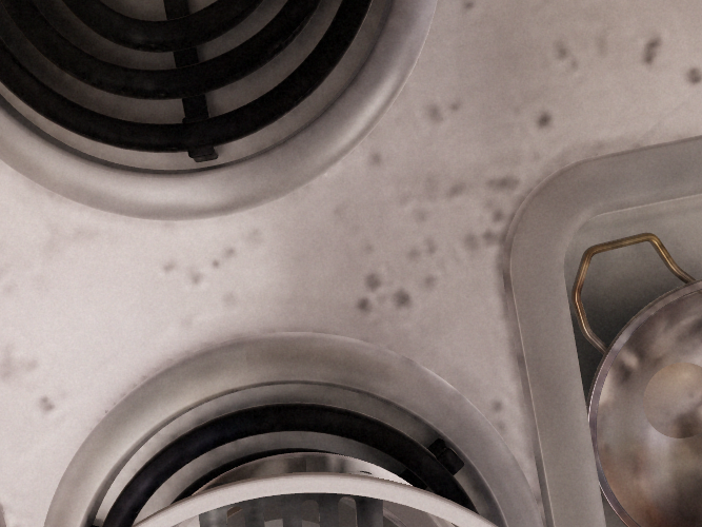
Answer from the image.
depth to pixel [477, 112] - 0.177 m
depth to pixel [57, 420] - 0.171 m
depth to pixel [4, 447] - 0.170 m
